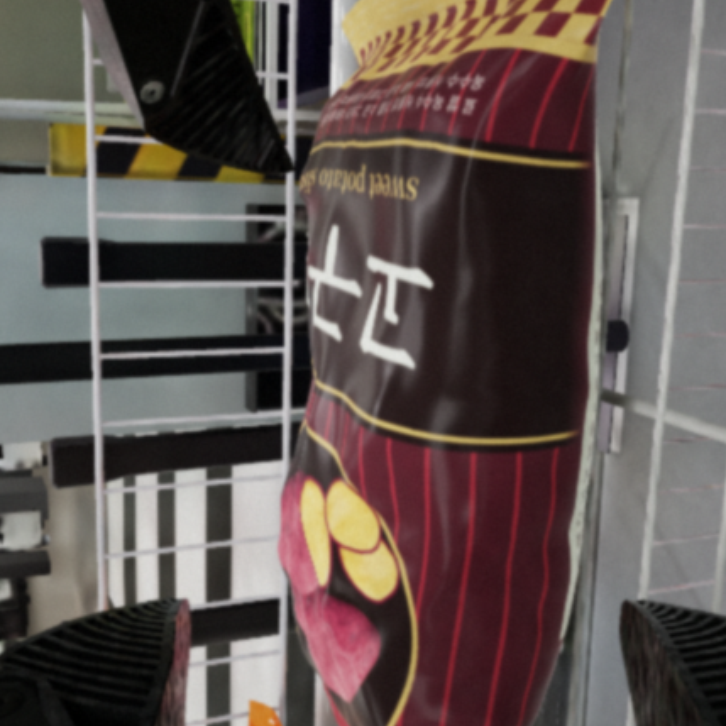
Which is the more distant of the black bar located at 229,452 and point 190,46?
The black bar located at 229,452.
How far back from the lens is point 312,178 (metres)?
0.3 meters.
Say which is more distant from the camera: point 251,393 or point 251,341.
Point 251,393.
Which lies at a shorter distance from the camera: point 401,583 or point 633,144?
Point 401,583.
What's the range from the camera to point 601,720 (metres)?
1.6 meters.
In the actual world, the black bar located at 229,452 is how far from point 312,178 (metres)?
1.4 meters.
